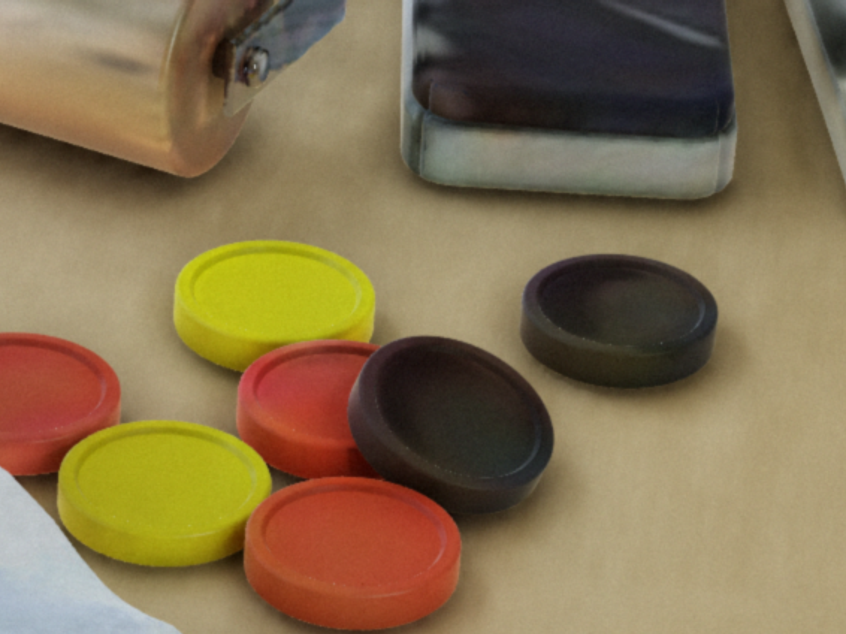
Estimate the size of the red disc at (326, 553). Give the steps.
Real size ≈ 3.2 cm
Edges: (243, 553), (460, 553)
Size in the image = 460 - 243 = 217 px
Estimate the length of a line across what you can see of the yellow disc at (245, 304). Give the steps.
Real size ≈ 3.3 cm
Edges: (175, 322), (366, 276)
Size in the image = sqrt((366 - 175)^2 + (322 - 276)^2) = 196 px
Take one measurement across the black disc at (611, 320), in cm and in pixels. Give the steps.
Real size ≈ 3.2 cm
Edges: (520, 310), (715, 332)
Size in the image = sqrt((715 - 520)^2 + (332 - 310)^2) = 196 px
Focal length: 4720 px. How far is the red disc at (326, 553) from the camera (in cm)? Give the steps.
Distance = focal length * real size / size in the image = 4720 * 3.2 / 217 = 69.6 cm
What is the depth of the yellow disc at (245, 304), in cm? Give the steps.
Distance = focal length * real size / size in the image = 4720 * 3.3 / 196 = 79.5 cm
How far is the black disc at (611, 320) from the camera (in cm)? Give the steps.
Distance = focal length * real size / size in the image = 4720 * 3.2 / 196 = 77.1 cm
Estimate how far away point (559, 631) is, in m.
0.70
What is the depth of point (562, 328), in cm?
75.8
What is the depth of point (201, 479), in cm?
71.5
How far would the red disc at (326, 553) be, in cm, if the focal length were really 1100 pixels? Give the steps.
Distance = focal length * real size / size in the image = 1100 * 3.2 / 217 = 16.2 cm
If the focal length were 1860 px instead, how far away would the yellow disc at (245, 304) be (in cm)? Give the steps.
Distance = focal length * real size / size in the image = 1860 * 3.3 / 196 = 31.3 cm
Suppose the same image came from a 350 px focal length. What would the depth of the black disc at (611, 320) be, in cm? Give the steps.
Distance = focal length * real size / size in the image = 350 * 3.2 / 196 = 5.7 cm
